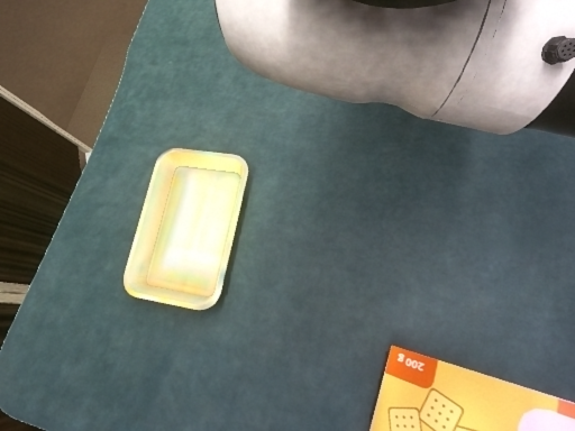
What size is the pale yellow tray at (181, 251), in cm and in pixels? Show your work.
Actual size: about 19.1 cm
Edges: (168, 304), (202, 151)
Apparent size = sqrt((202 - 168)^2 + (304 - 151)^2) = 157 px
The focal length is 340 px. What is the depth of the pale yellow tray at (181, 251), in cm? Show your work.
Depth = focal length * actual size / apparent size = 340 * 19.1 / 157 = 41.4 cm
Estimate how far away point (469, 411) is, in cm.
26.9
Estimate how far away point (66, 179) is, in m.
0.99
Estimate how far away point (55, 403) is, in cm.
40.1
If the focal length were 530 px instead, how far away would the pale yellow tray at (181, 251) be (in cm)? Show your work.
Depth = focal length * actual size / apparent size = 530 * 19.1 / 157 = 64.5 cm
